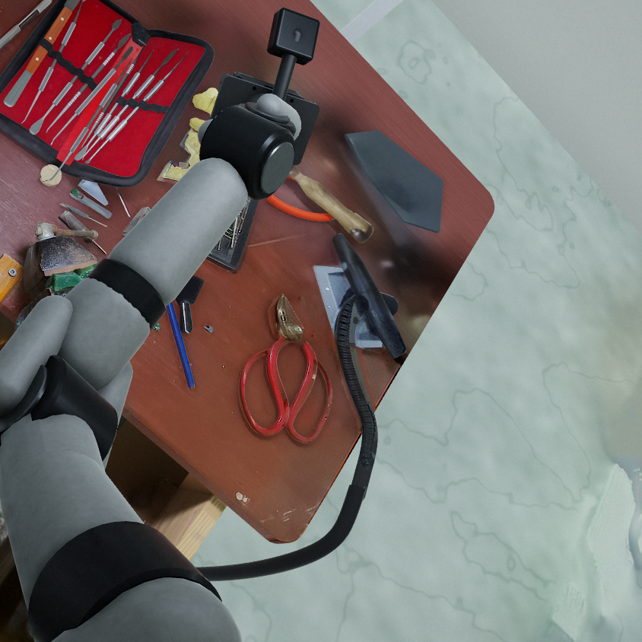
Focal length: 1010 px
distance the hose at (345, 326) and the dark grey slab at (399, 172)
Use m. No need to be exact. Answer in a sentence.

It comes to 0.24 m.

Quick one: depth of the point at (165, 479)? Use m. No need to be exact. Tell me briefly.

Around 1.18 m.

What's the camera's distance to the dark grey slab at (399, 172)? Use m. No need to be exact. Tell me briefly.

Depth: 1.25 m.

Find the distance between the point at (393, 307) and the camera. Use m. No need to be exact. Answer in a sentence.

The depth is 1.18 m.

